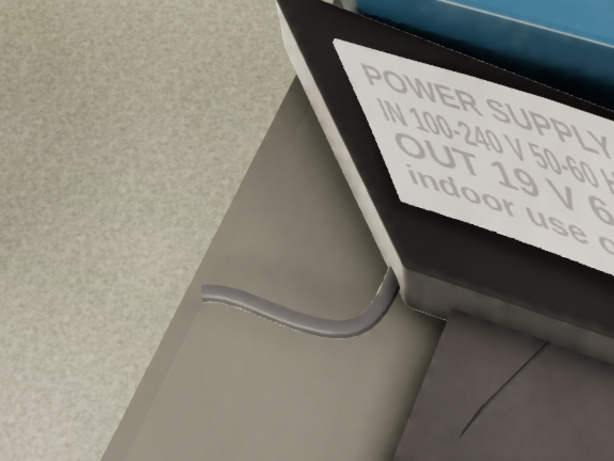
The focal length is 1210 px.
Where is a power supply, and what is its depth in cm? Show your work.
Location: (472, 172)
Opposite edges: (466, 312), (552, 88)
Span in the image = √((552 − 466)² + (312 − 88)²) = 240 px
True span ≈ 9.0 cm
Depth = focal length × true span ÷ span in the image = 1210 × 9.0 ÷ 240 = 45.4 cm
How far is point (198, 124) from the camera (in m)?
1.427
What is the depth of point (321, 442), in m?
0.422
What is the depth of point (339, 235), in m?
0.461
